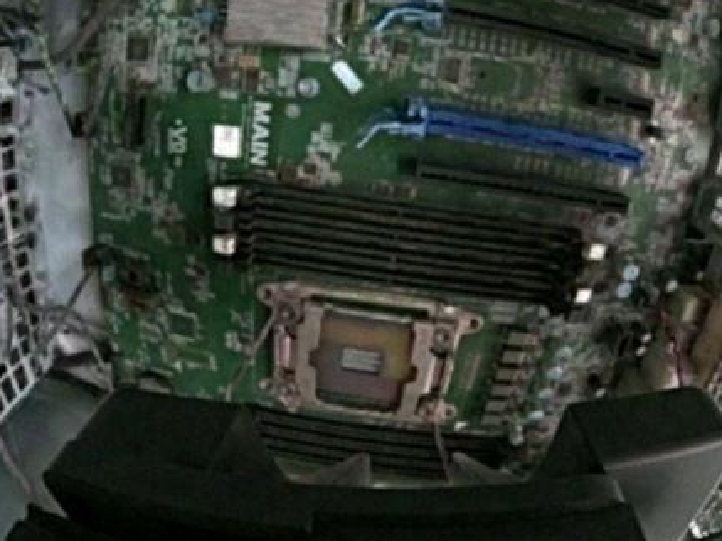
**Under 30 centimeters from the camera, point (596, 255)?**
Yes.

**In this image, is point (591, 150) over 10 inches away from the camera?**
No.

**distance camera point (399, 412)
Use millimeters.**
224

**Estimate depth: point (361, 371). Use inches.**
8.7

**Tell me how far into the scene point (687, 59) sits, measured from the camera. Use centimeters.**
14.1

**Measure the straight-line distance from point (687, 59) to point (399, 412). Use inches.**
8.3

